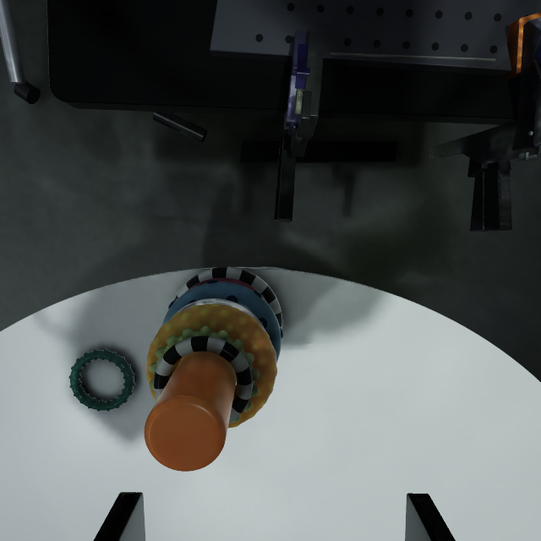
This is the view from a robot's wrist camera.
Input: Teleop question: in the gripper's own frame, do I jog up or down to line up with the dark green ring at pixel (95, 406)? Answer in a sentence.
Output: In the gripper's frame, the vertical direction toward the dark green ring at pixel (95, 406) is down.
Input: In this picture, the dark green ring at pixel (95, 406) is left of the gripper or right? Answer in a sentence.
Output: To center on the dark green ring at pixel (95, 406), the arm must translate left.
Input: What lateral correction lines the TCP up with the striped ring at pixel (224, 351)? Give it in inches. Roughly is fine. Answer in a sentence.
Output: The left/right gap between the gripper fingers and the striped ring at pixel (224, 351) measures 1 in to the left.
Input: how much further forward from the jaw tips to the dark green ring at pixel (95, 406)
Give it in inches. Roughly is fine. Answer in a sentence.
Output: Only counting the approach direction, the dark green ring at pixel (95, 406) is forward of the fingertip plane by 9 in.
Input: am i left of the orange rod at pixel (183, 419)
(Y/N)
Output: N.
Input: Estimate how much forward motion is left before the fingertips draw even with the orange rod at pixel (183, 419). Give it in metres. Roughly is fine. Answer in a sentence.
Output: For the fingertips to be even with the orange rod at pixel (183, 419), the arm must advance 0.04 m.
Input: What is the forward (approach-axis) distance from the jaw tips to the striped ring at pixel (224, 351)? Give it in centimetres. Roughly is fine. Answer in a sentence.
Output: Moving straight along its axis, the tool tip reaches the level of the striped ring at pixel (224, 351) after 9 cm.
